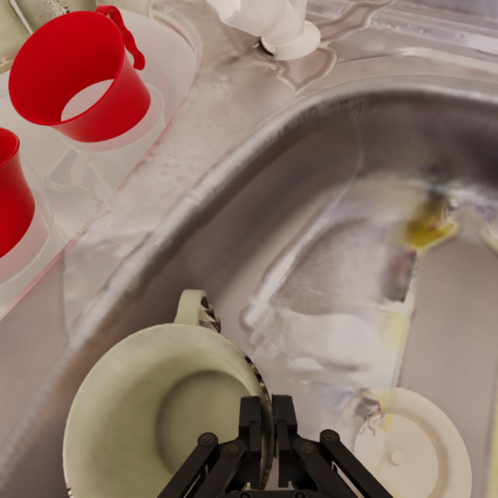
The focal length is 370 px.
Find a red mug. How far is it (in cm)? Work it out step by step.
Position in the image: (97, 43)
Edges: (48, 21), (107, 140)
Span in pixels = sqrt((107 - 48)^2 + (140 - 21)^2) = 133 px
Physical span: about 9.2 cm
Distance = focal length * physical span / span in pixels = 370 * 9.2 / 133 = 25.6 cm
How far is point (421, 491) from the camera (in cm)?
23.6
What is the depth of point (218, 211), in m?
0.247
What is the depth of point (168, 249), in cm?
21.9
